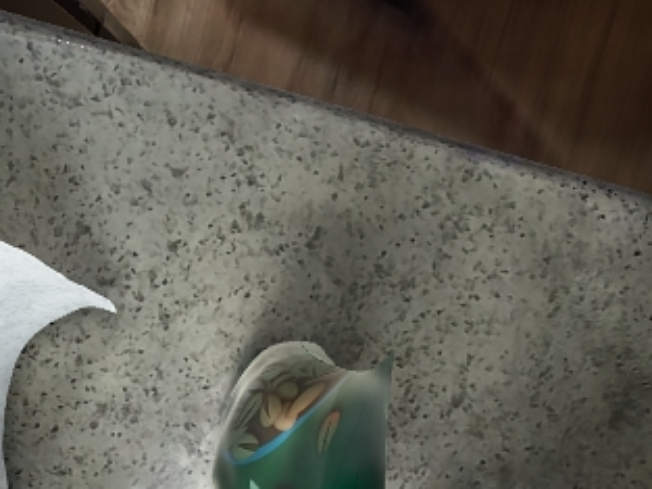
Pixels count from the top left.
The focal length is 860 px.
Input: What's the straight distance from the surface at (355,34) over to the green nut bag at (321,477)?
Output: 107.6 centimeters
Input: From the surface at (390,61), how far is the surface at (369,55)?
Output: 3.3 centimeters
Input: How far away does the surface at (369,55) sit from the point where this was shot?
Output: 130.7 centimeters
Input: Out of the green nut bag at (321,477) and the surface at (355,34), which is closer in?
Output: the green nut bag at (321,477)
Input: What's the depth of the surface at (211,184) in this frame?
Output: 44.4 centimeters
Input: What is the distance between the camera and the surface at (390,61)?
Output: 131.0 centimeters
Input: Taking 70 centimeters as the threshold, is the surface at (119,383) beyond it from the camera?
Output: no
Input: Determine whether the surface at (48,327) is positioned at a distance of less than 100 centimeters from the camera.
Output: yes
